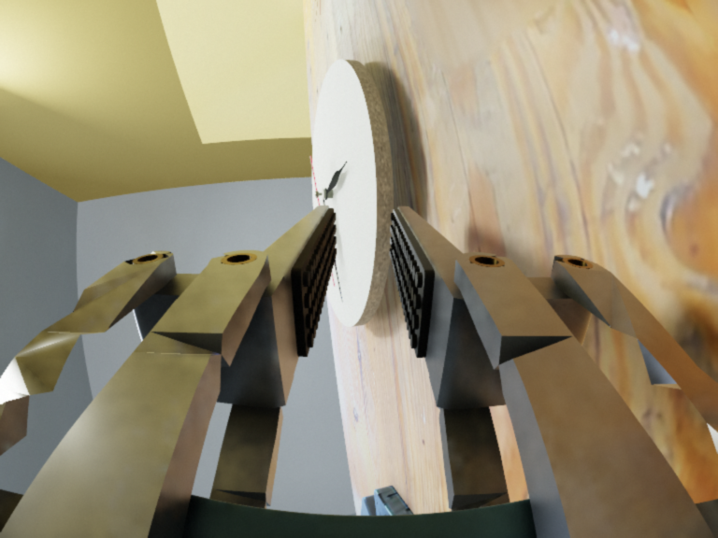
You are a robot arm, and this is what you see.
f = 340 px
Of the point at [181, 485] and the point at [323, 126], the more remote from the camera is the point at [323, 126].
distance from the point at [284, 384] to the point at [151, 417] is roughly 4 cm
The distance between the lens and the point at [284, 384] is 6 cm.
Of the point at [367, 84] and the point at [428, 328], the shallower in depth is the point at [428, 328].
